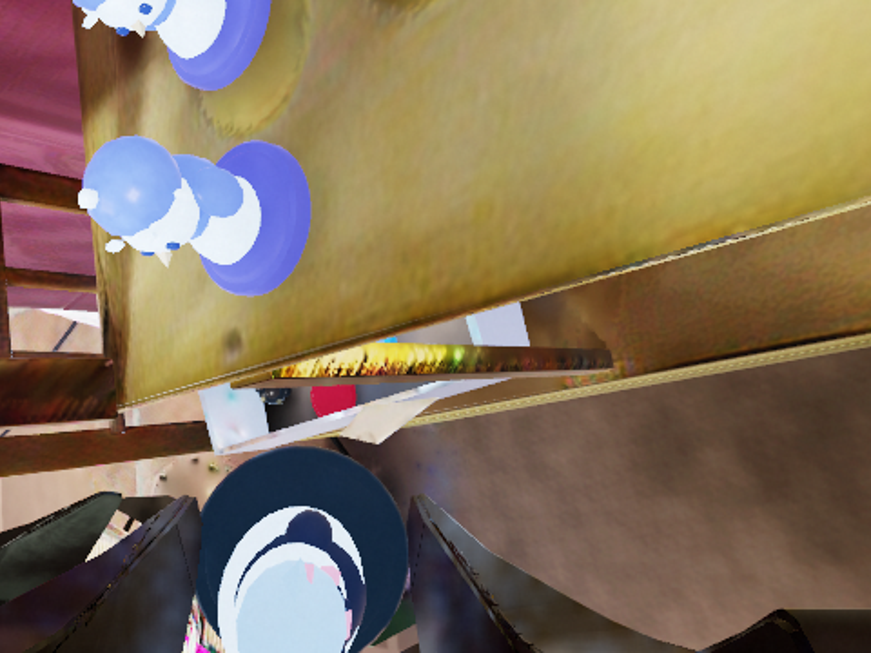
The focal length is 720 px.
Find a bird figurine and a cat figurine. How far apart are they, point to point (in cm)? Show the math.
Bird figurine: at (167, 207), depth ≈ 18.0 cm
Cat figurine: at (313, 574), depth ≈ 11.2 cm
Difference across the image ≈ 7.9 cm
Depth difference = 18.0 − 11.2 = 6.8 cm
Straight-line distance = √(difference across the image² + depth difference²) = √(7.9² + 6.8²) = 10.4 cm
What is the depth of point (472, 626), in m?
0.092
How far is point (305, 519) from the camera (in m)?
0.129
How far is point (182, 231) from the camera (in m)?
0.186
